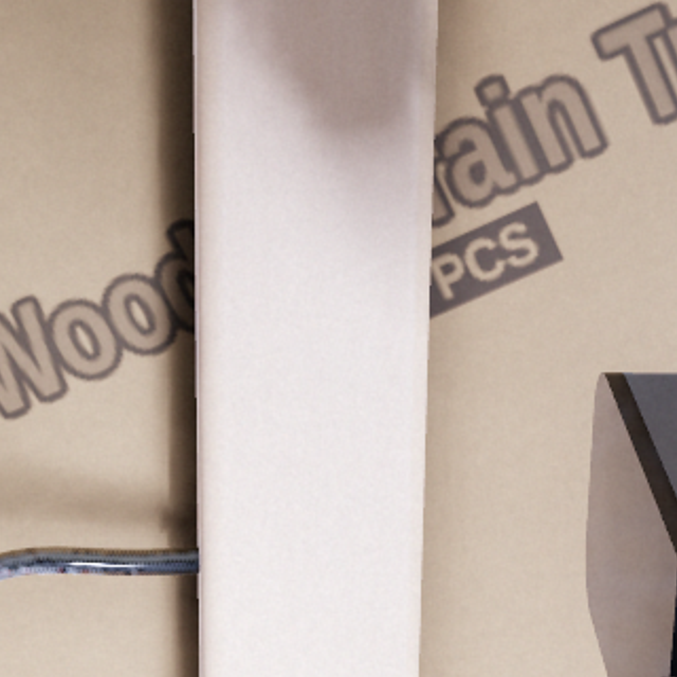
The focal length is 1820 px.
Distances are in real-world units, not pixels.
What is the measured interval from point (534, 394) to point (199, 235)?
0.154 feet

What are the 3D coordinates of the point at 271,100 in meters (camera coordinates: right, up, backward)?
(-0.007, 0.025, -0.189)

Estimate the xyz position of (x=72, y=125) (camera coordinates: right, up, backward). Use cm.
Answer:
(-3.0, 2.4, -20.5)

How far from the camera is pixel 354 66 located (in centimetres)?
18.9

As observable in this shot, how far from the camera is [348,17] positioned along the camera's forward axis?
187mm

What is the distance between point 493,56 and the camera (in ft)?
0.66

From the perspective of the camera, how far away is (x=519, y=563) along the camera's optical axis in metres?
0.22

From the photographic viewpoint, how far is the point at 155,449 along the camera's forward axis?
0.718ft

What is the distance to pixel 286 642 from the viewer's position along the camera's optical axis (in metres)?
0.21

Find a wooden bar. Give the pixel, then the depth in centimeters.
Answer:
(328, 123), 19.1 centimeters

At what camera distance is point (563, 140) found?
0.21 meters

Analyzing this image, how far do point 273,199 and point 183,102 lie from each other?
0.065ft

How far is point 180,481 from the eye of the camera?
22.0 centimetres

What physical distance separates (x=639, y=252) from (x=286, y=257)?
4.3 centimetres
